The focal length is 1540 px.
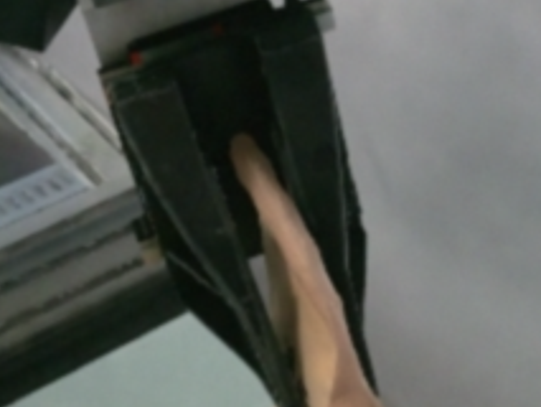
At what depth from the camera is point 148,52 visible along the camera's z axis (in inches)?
19.70

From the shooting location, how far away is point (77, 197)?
979 mm

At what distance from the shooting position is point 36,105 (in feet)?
3.49

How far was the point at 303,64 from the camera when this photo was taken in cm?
49.2

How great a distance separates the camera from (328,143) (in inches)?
19.83

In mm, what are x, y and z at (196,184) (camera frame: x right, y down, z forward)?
(-24, -6, 500)

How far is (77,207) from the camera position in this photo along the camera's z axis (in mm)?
970

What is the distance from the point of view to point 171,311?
3.010ft

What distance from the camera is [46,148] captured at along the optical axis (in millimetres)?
1022

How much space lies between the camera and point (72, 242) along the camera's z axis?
0.94 m

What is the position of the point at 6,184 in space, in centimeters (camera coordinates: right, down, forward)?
(-17.1, -1.2, 99.2)
